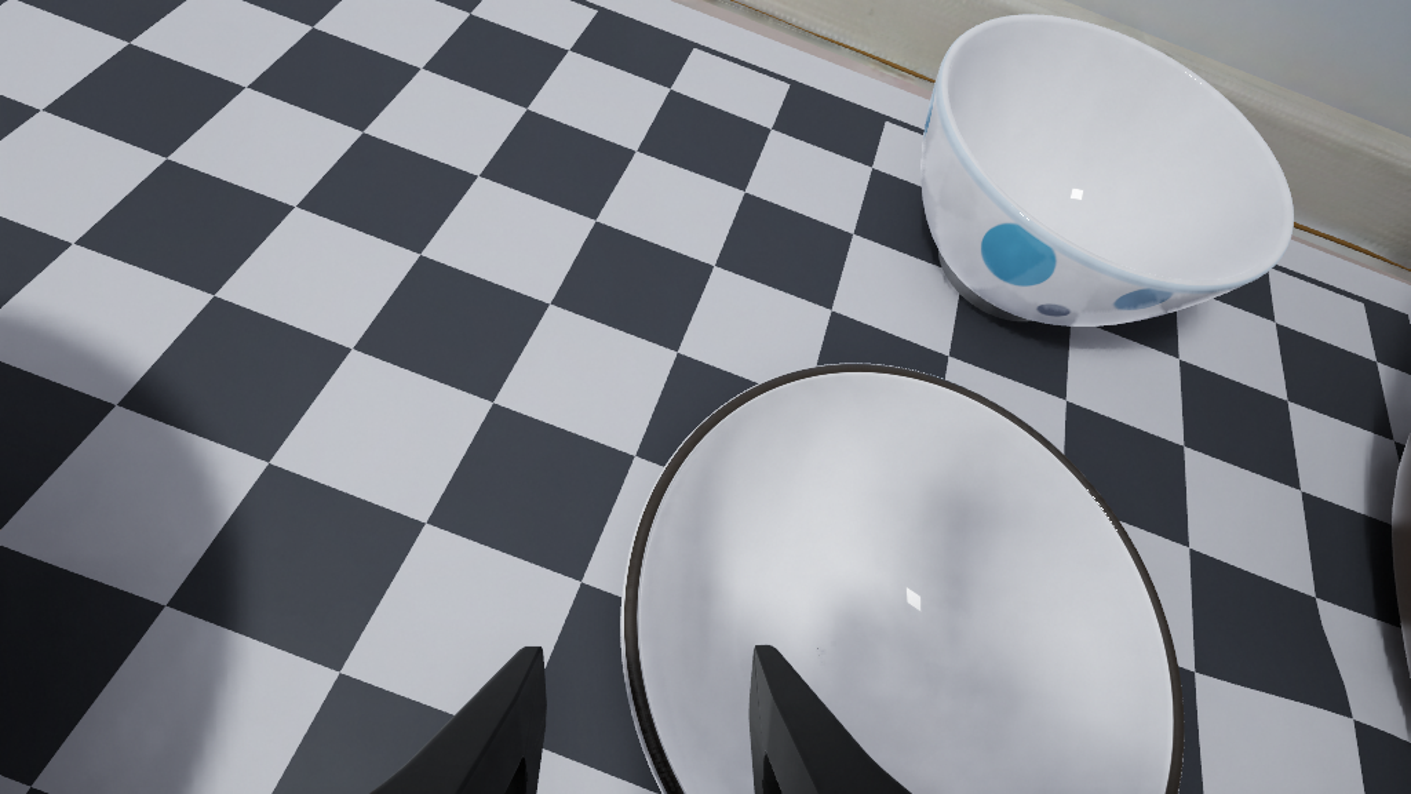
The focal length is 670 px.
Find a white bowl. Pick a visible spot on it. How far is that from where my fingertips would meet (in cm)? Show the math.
Where the fingertips would meet: at (649, 677), depth ≈ 10.3 cm
White bowl: at (1094, 138), depth ≈ 25.5 cm
Forward = object depth - fingertip depth = 25.5 - 10.3 = 15.2 cm
Right of the fingertips ≈ 15.6 cm
Down from the fingertips ≈ -14.1 cm
Distance = √(forward² + right² + down²) = √(15.2² + 15.6² + (-14.1)²) = 25.9 cm
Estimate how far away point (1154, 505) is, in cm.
22.4
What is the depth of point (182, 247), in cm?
20.4
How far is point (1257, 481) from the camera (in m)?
0.24
